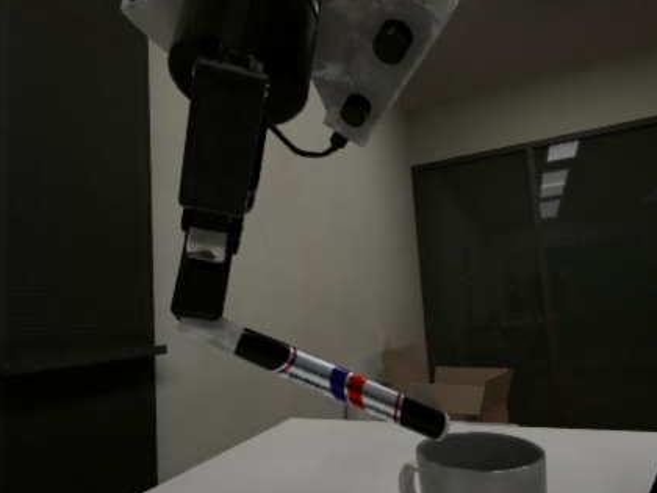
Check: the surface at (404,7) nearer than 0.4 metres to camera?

yes

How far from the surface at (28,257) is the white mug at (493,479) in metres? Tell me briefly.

Straight line: 0.815 metres.

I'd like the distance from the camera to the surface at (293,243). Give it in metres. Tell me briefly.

Its depth is about 1.600 metres.

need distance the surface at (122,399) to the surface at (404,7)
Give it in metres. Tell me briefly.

Looks like 0.909 metres.

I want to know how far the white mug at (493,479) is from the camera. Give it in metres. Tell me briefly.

The white mug at (493,479) sits about 0.235 metres away.

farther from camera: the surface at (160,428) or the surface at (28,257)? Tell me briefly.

The more distant is the surface at (160,428).

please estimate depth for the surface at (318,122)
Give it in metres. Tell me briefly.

That's 1.952 metres.

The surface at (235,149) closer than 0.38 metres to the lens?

yes

